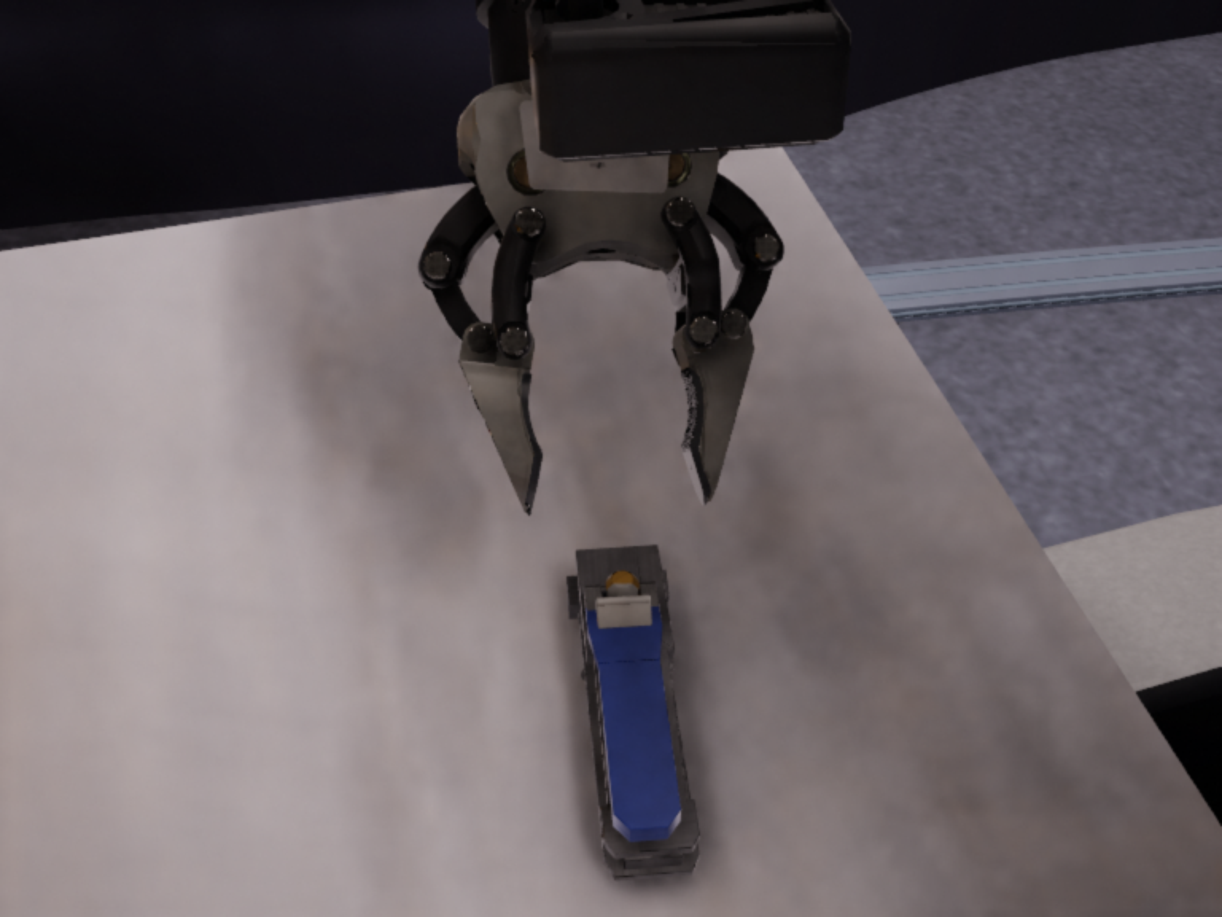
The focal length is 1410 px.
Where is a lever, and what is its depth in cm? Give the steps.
Location: (632, 688)
Edge pixels: (603, 714), (666, 708)
Span in pixels = √((666 − 603)² + (714 − 708)²) = 63 px
True span ≈ 1.8 cm
Depth = focal length × true span / span in pixels = 1410 × 1.8 / 63 = 40.3 cm
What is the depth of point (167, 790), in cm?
40.5
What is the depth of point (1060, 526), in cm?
135.9
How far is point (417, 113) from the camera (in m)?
1.681
